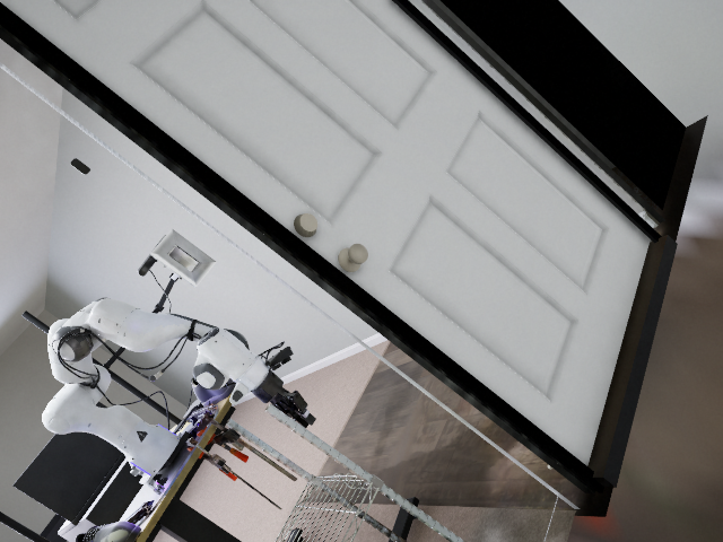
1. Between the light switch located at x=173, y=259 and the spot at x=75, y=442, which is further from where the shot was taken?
spot at x=75, y=442
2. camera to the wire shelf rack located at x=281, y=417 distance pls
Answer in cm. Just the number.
139
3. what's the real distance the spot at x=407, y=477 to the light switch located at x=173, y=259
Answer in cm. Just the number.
164
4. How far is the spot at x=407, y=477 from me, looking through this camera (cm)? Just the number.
258
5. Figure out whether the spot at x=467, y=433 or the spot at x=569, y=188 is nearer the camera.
spot at x=569, y=188
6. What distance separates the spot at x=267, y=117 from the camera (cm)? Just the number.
153
